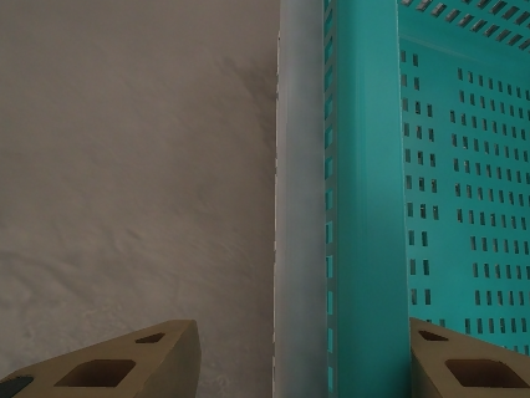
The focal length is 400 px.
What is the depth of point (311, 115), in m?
0.11
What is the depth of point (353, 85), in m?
0.08
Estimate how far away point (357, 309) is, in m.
0.07
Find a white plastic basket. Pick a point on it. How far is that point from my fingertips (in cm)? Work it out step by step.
Where the fingertips would meet: at (293, 336), depth ≈ 9.8 cm
White plastic basket: at (299, 134), depth ≈ 10.7 cm
Forward = object depth - fingertip depth = 10.7 - 9.8 = 0.9 cm
Right of the fingertips ≈ 0.2 cm
Down from the fingertips ≈ -5.1 cm
Distance = sqrt(forward^2 + right^2 + down^2) = sqrt(0.9^2 + 0.2^2 + (-5.1)^2) = 5.2 cm
